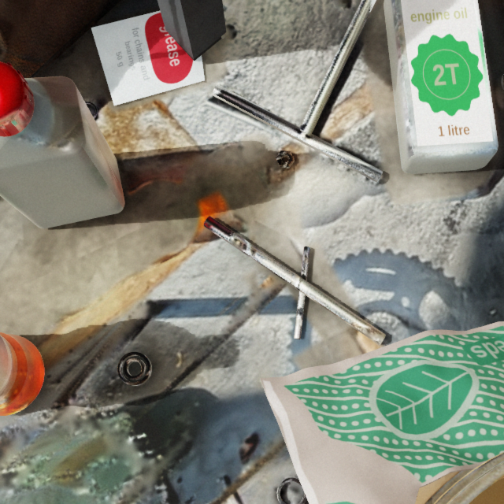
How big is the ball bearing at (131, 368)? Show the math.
Real span: about 3.0 cm
Edges: (117, 368), (151, 368)
Span in pixels = 151 - 117 = 34 px
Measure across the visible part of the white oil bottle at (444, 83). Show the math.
Real span: about 8.5 cm
Edges: (393, 89), (488, 78)
Span in pixels = sqrt((488 - 393)^2 + (89 - 78)^2) = 96 px
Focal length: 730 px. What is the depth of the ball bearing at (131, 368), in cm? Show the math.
Depth = focal length * real span / span in pixels = 730 * 3.0 / 34 = 64.4 cm
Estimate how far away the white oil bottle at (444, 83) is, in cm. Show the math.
Depth = focal length * real span / span in pixels = 730 * 8.5 / 96 = 64.6 cm
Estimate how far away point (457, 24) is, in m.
0.652
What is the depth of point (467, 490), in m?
0.345
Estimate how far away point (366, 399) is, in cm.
41.7
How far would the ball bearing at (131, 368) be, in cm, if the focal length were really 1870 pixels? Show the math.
Depth = focal length * real span / span in pixels = 1870 * 3.0 / 34 = 165.0 cm
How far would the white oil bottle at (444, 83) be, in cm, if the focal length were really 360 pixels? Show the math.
Depth = focal length * real span / span in pixels = 360 * 8.5 / 96 = 31.9 cm
